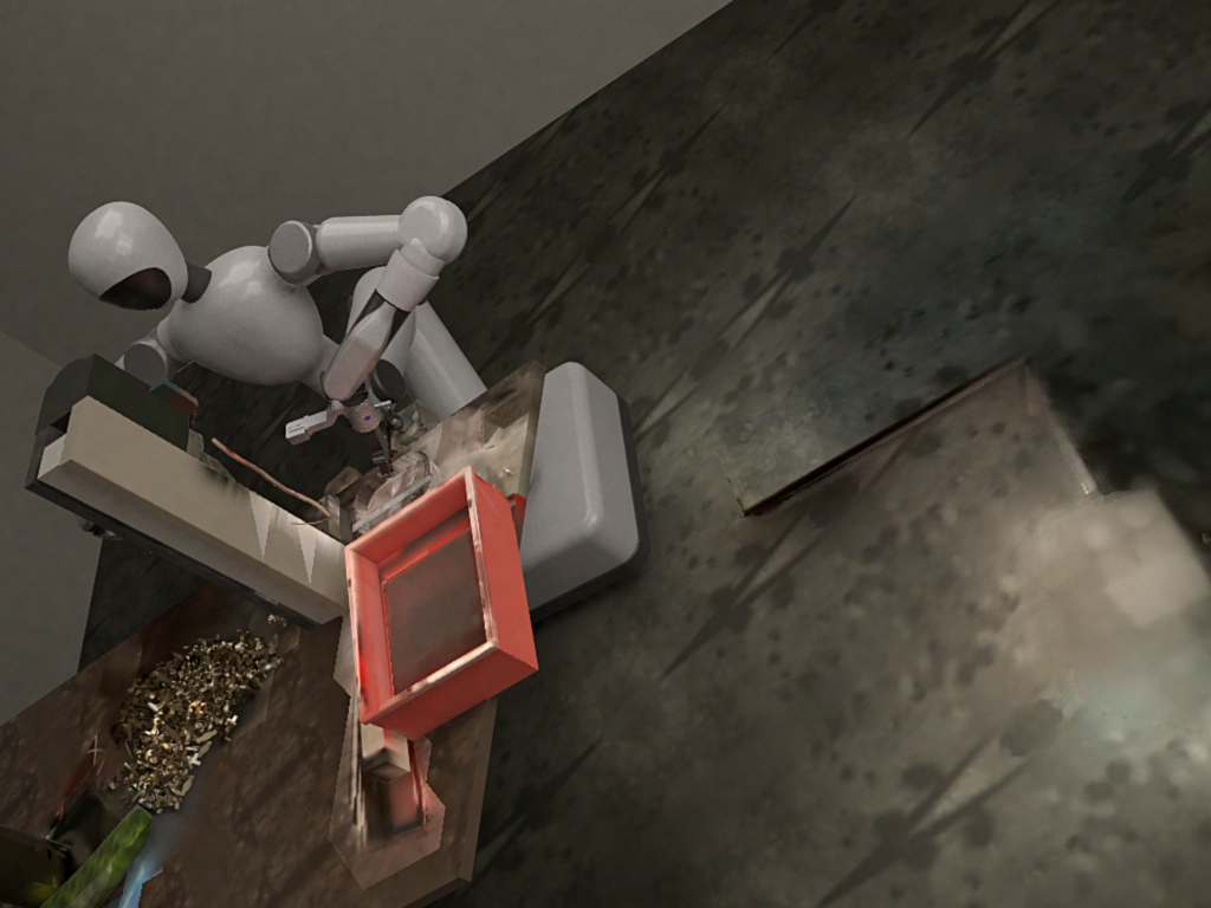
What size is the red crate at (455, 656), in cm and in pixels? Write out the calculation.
True span ~ 41.7 cm
Edge pixels: (416, 500), (453, 717)
Span in pixels = sqrt((453 - 416)**2 + (717 - 500)**2) = 220 px
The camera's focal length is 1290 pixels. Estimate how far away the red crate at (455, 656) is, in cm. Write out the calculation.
Distance from the camera = focal length * true span / span in pixels = 1290 * 41.7 / 220 = 244.5 cm
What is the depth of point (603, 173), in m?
4.198
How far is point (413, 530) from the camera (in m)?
2.468
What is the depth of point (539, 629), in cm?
338.8
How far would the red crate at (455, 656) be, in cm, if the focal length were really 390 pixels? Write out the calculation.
Distance from the camera = focal length * true span / span in pixels = 390 * 41.7 / 220 = 73.9 cm
